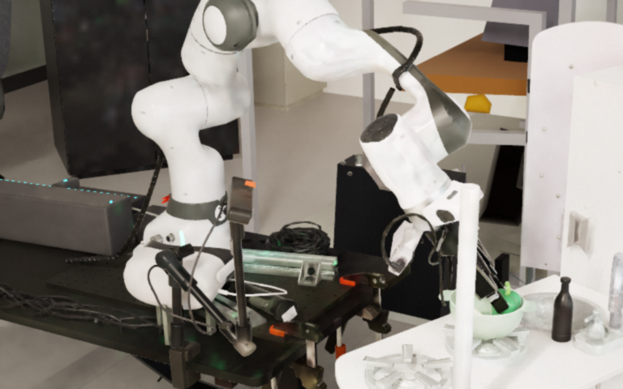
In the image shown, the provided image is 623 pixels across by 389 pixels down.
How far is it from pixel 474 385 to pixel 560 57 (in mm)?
768

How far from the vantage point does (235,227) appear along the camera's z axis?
194.4cm

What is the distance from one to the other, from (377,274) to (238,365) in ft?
1.31

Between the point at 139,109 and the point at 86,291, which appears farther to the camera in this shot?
the point at 86,291

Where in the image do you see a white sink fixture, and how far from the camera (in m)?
[595, 332], 1.899 m

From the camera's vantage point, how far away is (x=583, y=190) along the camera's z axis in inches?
82.44

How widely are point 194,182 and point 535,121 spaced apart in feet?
2.25

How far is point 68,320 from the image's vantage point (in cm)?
237.6

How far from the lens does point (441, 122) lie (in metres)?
1.88

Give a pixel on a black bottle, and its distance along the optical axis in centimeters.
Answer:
[562,330], 192.5 centimeters

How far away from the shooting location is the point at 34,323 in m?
2.39

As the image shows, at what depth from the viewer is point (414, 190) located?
1816mm

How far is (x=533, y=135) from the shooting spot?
2.36 m

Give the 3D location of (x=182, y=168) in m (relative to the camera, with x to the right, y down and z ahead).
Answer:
(-0.257, -0.051, 2.371)

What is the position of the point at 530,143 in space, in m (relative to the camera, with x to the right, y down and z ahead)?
(0.435, -0.102, 2.367)

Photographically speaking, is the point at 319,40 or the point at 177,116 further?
the point at 177,116

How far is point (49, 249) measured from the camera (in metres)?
2.75

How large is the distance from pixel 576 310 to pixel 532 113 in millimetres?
445

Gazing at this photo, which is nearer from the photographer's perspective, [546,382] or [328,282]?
[546,382]
